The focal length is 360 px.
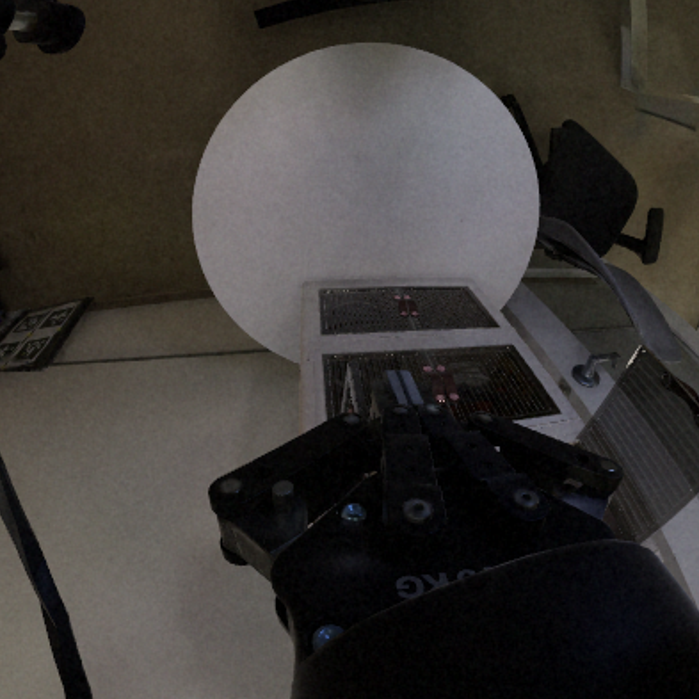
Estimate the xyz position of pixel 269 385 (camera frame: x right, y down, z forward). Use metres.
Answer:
(-0.243, 0.109, 1.082)

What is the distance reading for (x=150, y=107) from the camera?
3.669 feet

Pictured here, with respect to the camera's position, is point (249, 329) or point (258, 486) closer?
point (258, 486)

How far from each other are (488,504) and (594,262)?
3.308ft

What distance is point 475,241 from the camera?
89.1 cm

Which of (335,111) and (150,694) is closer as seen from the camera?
(150,694)

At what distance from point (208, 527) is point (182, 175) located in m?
1.371

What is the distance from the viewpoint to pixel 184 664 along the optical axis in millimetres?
438

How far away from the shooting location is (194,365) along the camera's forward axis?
3.803ft

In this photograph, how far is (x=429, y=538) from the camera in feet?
0.203

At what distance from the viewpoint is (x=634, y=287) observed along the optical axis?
1.007 m

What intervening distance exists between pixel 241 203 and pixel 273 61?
855mm

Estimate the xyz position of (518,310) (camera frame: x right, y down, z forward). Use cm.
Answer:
(58.8, -13.5, 116.4)

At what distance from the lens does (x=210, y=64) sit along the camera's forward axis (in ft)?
3.478

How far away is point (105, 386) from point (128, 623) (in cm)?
82.4

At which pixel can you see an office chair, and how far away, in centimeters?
(582, 182), 103.2 centimeters

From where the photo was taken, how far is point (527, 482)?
0.076m

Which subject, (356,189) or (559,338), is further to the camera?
(559,338)
